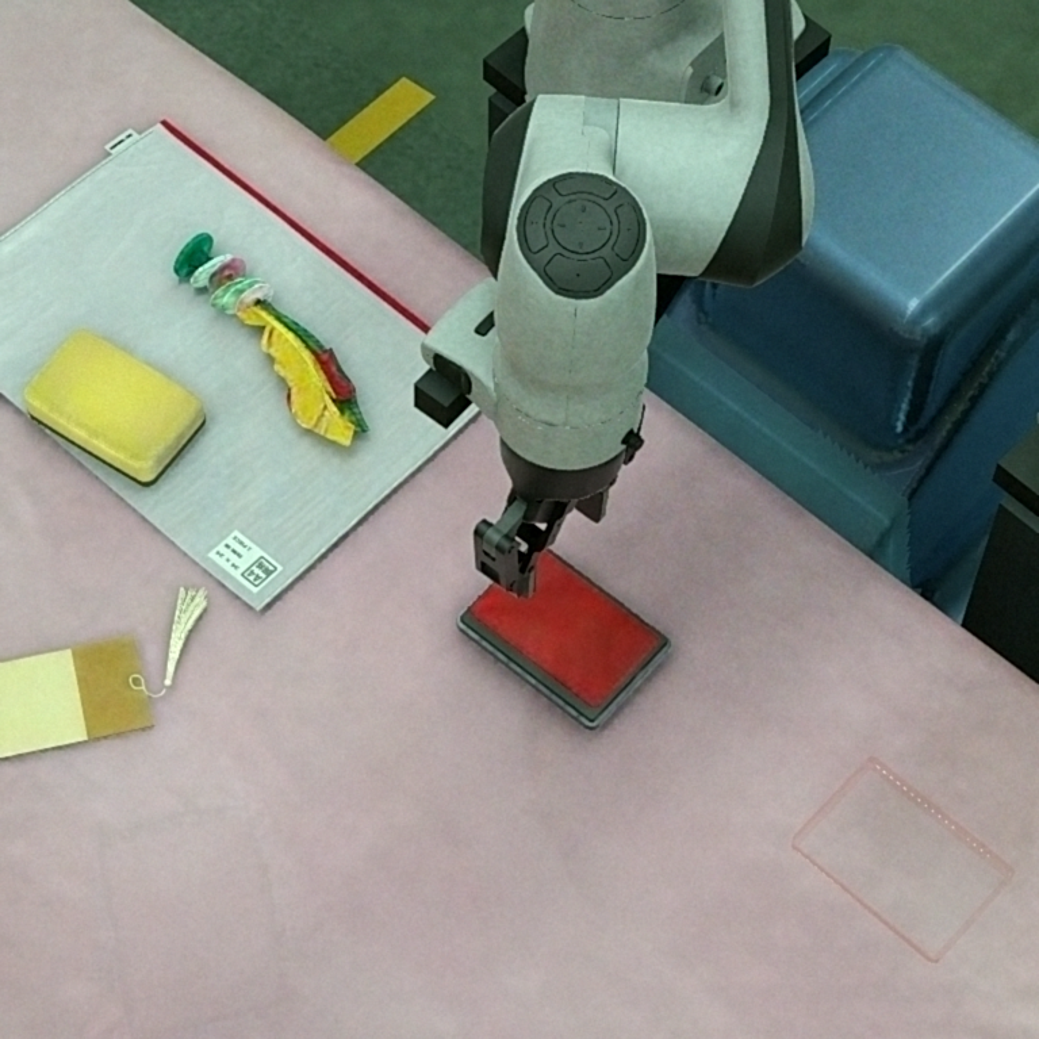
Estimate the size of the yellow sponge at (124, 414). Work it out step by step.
True size ~ 11.3 cm
Endpoints: (45, 365), (183, 450)
Size in pixels = sqrt((183 - 45)**2 + (450 - 365)**2) = 162 px
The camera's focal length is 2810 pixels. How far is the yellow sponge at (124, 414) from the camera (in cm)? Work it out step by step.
Distance = focal length * true size / size in pixels = 2810 * 11.3 / 162 = 196.0 cm
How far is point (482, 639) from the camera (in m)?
1.884
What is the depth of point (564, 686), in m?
1.861
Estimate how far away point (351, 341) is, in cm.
200.7
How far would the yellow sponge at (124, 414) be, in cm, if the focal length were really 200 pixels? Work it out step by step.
Distance = focal length * true size / size in pixels = 200 * 11.3 / 162 = 14.0 cm
